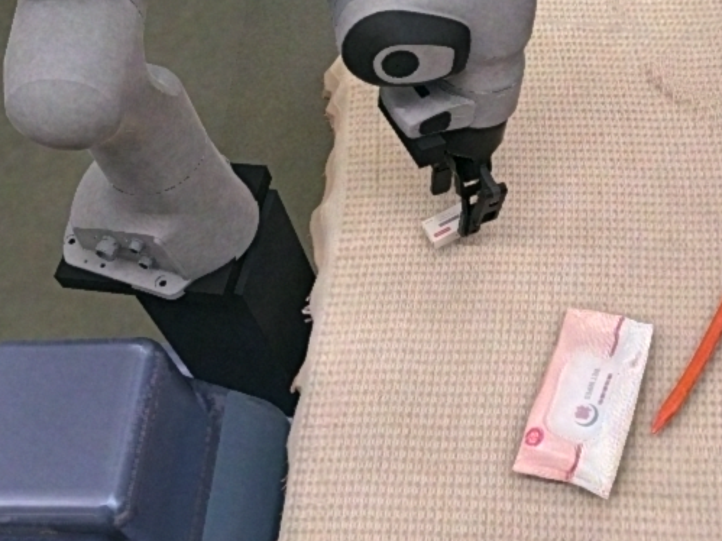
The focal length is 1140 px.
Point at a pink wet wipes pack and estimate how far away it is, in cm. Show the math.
Location: (605, 365)
Opposite edges: (539, 385), (633, 413)
Size in the image = sqrt((633 - 539)^2 + (413 - 385)^2) = 98 px
True size ≈ 9.0 cm
Distance from the camera = focal length * true size / size in the image = 1140 * 9.0 / 98 = 104.7 cm
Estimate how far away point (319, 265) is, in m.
1.240
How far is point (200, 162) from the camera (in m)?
1.146
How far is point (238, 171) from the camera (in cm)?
130.5
